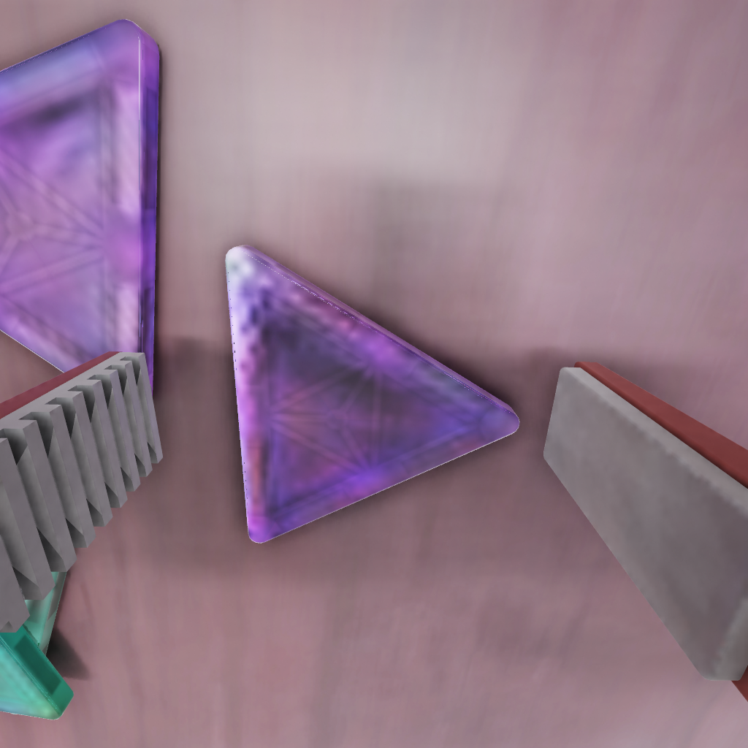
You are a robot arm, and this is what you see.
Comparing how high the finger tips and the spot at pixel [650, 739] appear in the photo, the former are higher.
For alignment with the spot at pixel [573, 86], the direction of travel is right.
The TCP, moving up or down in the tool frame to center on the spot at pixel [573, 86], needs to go 54mm up.
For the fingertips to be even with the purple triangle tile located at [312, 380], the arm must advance 15mm.
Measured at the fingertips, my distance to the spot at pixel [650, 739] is 171mm.
